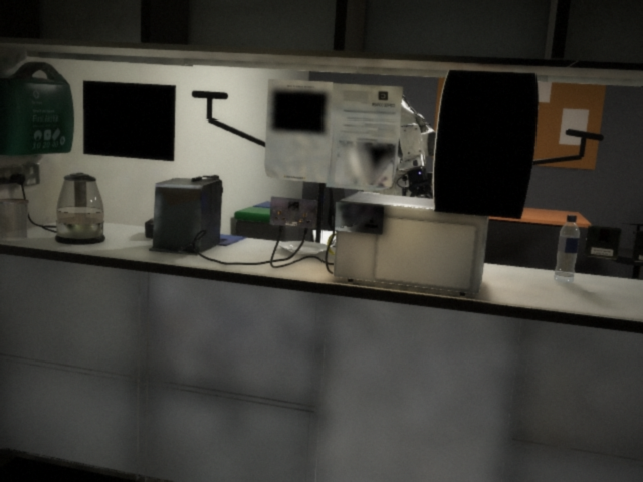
**Of the microwave at [458, 239] and the glass kettle at [74, 227], which is a longer way from the camera?
(A) the microwave
(B) the glass kettle**
(B)

**How much distance separates the camera from the spot at pixel [239, 314]?
(A) 210cm
(B) 114cm**
(A)

**Camera distance of the spot at pixel [50, 91]?
(A) 238cm
(B) 149cm**
(A)

**Guess how far the water bottle at [571, 229] is from the lens.
(A) 1382cm
(B) 402cm
(C) 217cm
(D) 745cm**
(C)

